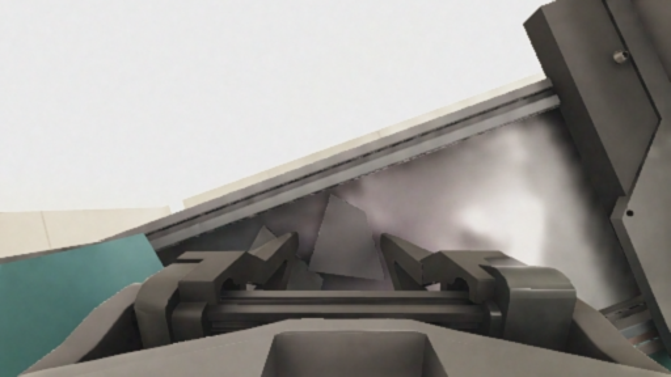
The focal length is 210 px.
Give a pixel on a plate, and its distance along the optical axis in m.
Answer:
(344,255), 0.155 m

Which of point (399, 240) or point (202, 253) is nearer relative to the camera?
point (202, 253)

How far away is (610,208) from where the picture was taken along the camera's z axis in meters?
0.136

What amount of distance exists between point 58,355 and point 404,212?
164mm

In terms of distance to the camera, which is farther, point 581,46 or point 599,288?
point 599,288

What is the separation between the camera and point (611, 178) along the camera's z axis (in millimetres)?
130

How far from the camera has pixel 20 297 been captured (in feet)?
0.312

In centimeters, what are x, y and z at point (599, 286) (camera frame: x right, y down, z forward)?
(19.2, 7.1, 15.4)

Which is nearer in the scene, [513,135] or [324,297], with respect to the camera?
[324,297]

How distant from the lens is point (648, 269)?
0.122 m

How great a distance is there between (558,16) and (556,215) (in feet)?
0.437

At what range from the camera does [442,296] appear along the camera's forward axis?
72mm

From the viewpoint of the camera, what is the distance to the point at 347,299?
0.071 meters

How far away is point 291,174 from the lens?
0.144 m

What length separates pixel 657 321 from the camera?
125mm

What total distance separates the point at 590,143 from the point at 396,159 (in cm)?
12.1

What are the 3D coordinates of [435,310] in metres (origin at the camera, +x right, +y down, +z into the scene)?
(0.031, 0.038, 0.066)

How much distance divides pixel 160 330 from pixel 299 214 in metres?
0.106
